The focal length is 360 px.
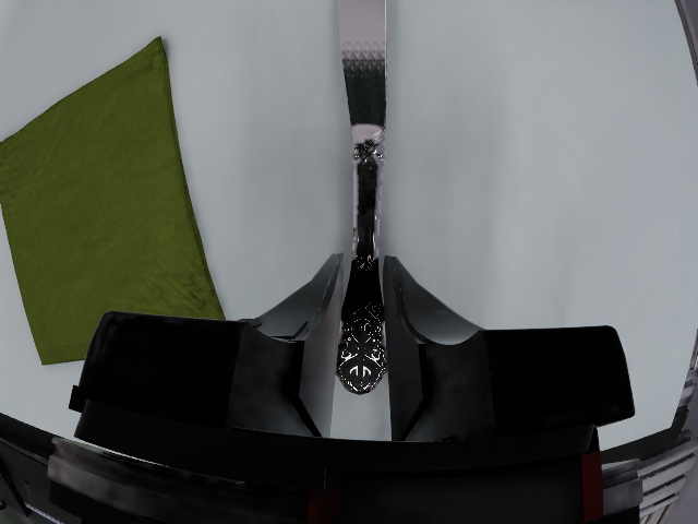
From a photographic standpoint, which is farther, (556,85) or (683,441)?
(683,441)

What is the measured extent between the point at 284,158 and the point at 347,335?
101 mm

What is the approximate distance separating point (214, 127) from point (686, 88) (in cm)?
33.9

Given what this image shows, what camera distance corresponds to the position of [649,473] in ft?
0.71

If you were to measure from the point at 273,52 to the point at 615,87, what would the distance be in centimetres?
21.7

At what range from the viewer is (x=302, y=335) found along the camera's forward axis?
7.0 centimetres

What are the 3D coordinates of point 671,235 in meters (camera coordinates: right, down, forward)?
(0.227, -0.019, 0.177)

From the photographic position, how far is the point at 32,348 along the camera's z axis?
0.709ft

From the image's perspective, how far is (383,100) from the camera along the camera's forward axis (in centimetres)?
13.3

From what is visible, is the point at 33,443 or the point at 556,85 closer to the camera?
the point at 556,85

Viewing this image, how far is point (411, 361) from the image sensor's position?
76 mm

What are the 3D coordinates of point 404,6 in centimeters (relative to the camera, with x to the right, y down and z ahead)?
(3.2, -14.8, 16.7)

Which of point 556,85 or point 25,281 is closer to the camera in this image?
point 556,85

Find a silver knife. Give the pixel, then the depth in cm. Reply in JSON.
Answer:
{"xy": [358, 54], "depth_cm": 13.1}

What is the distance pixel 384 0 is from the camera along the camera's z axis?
12.6 centimetres

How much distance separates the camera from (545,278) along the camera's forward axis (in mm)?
187

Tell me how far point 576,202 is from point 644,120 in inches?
3.45

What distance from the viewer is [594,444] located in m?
0.03
